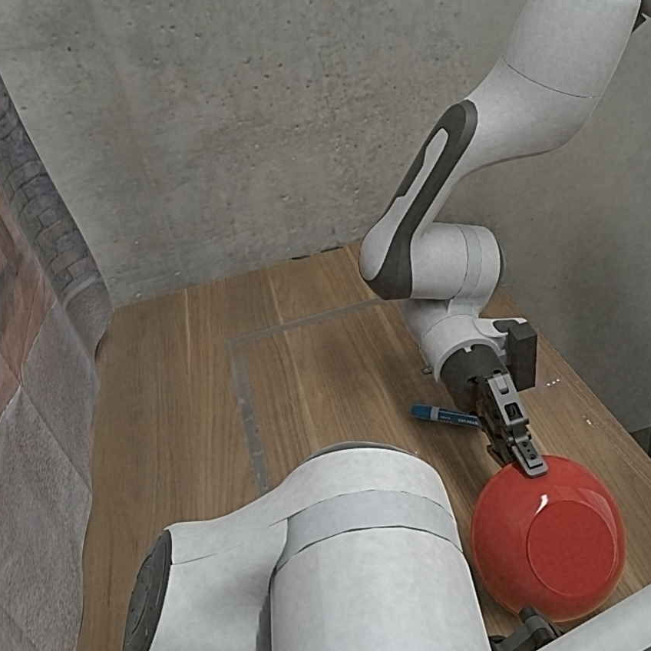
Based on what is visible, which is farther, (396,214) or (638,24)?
(396,214)

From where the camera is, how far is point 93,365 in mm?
1013

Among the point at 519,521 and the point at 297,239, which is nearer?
the point at 519,521

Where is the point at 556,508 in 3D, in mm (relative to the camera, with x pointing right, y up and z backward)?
(224, -176, -641)

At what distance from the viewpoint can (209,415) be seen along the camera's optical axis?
102.5 cm

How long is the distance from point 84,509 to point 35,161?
1.715ft

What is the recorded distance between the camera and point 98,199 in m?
1.207

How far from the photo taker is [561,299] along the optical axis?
1586 mm

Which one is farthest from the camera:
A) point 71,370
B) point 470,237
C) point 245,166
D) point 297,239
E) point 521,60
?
point 297,239

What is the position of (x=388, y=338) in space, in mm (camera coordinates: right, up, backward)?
(105, -20, -1097)

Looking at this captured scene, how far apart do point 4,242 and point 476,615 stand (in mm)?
723

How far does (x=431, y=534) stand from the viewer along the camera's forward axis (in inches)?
11.84

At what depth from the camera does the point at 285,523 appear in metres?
0.316

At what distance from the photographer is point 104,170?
1.178 metres

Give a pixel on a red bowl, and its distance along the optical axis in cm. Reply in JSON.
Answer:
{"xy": [557, 534], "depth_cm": 63.8}

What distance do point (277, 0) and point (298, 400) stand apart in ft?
2.206

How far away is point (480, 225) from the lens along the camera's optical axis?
4.645 feet

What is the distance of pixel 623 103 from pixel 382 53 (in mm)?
543
